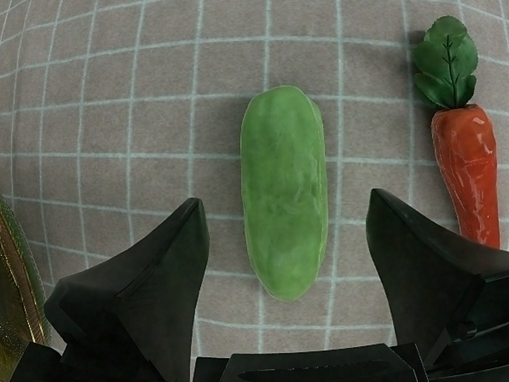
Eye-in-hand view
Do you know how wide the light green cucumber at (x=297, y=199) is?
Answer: That'd be about 4.5 cm.
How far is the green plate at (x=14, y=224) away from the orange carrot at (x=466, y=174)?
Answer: 32.3 cm or so.
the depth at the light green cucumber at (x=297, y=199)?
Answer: Depth: 14.2 cm.
